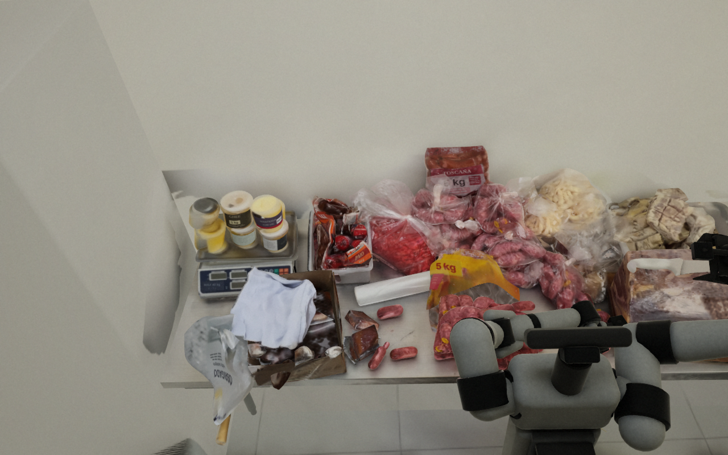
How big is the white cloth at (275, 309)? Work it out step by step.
Physical span ≈ 23.5 cm
Endpoints: (236, 300), (312, 319)
Apparent span = √((312 − 236)² + (319 − 300)²) = 78 px
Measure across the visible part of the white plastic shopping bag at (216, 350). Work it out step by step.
Physical span ≈ 27.4 cm
Endpoints: (202, 317), (240, 402)
Apparent span = √((240 − 202)² + (402 − 317)²) = 93 px
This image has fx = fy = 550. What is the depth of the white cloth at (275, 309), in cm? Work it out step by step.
Depth = focal length × physical span ÷ apparent span = 550 × 23.5 ÷ 78 = 165.7 cm
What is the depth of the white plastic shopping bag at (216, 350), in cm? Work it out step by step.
Depth = focal length × physical span ÷ apparent span = 550 × 27.4 ÷ 93 = 162.0 cm
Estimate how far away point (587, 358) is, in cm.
94.9
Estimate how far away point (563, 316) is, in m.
1.42
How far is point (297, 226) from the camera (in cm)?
210.1
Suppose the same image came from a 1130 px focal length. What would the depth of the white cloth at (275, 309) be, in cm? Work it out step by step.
Depth = focal length × physical span ÷ apparent span = 1130 × 23.5 ÷ 78 = 340.4 cm
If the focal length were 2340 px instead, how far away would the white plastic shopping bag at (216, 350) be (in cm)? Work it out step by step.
Depth = focal length × physical span ÷ apparent span = 2340 × 27.4 ÷ 93 = 689.4 cm
